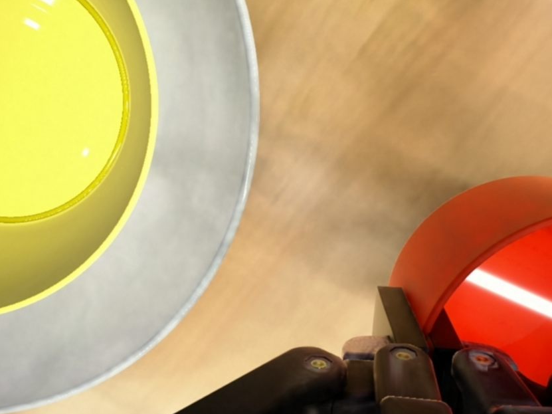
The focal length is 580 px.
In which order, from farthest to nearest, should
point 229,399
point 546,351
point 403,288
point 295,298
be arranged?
point 295,298
point 546,351
point 403,288
point 229,399

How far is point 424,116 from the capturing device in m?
0.214

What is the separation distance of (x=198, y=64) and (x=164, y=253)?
0.186 feet

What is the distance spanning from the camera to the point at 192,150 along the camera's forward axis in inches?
6.86

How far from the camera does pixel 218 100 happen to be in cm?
15.9

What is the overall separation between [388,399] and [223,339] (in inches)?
5.78

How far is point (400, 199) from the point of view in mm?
222

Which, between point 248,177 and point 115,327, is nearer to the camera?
point 248,177

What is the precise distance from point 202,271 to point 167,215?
1.30 inches

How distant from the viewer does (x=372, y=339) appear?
0.461 ft

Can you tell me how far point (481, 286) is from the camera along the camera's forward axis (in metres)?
0.185

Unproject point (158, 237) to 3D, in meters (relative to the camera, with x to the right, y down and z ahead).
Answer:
(-0.036, 0.009, 0.179)

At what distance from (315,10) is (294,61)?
0.063 feet

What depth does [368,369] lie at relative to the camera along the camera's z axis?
0.127 metres

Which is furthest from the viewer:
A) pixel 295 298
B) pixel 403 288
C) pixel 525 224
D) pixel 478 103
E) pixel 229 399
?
pixel 295 298

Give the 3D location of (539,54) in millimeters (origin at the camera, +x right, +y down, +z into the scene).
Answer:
(95, -55, 207)

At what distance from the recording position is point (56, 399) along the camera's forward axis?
0.161 metres

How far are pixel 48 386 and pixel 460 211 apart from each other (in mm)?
126

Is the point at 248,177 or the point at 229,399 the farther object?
the point at 248,177

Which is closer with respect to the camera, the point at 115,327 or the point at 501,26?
the point at 115,327

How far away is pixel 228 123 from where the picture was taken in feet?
0.509

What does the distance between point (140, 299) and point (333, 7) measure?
0.121m

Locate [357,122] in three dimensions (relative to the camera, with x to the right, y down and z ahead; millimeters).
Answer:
(30, -32, 215)
